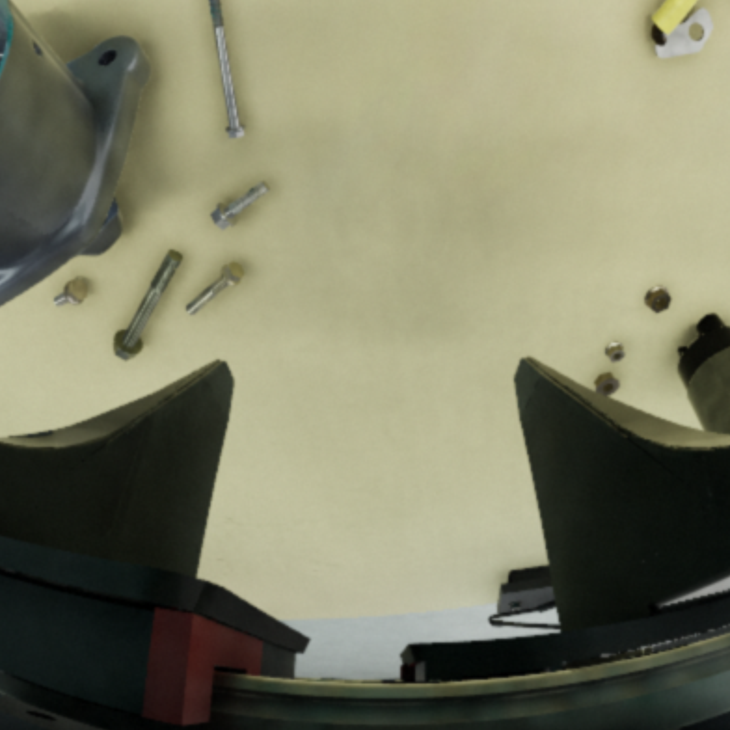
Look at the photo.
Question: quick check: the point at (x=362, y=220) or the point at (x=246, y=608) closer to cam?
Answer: The point at (x=246, y=608).

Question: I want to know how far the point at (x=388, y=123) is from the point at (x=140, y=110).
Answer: ~0.102m.

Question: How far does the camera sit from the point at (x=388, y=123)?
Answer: ~0.184m.

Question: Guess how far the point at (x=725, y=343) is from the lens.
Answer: ~0.227m.

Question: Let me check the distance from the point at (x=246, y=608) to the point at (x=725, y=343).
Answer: ~0.277m.

